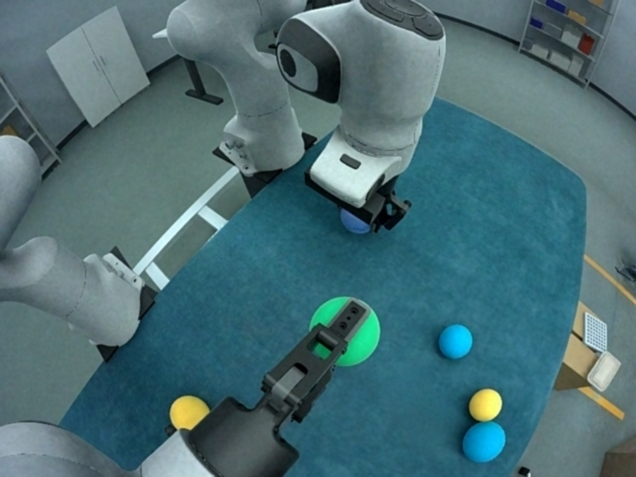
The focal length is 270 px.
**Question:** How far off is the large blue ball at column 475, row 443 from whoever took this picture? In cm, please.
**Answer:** 25 cm.

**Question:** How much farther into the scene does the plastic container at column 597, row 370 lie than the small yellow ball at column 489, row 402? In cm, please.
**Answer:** 30 cm.

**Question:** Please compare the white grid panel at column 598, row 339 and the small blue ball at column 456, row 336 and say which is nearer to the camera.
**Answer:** The small blue ball.

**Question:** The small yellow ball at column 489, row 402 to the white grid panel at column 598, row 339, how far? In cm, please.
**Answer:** 103 cm.

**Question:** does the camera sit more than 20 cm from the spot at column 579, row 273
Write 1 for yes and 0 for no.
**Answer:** 1

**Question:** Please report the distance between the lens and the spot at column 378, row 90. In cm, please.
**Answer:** 19 cm.

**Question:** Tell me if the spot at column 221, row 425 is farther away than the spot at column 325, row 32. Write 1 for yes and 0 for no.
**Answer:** 0

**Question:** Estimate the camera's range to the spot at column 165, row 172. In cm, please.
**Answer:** 169 cm.

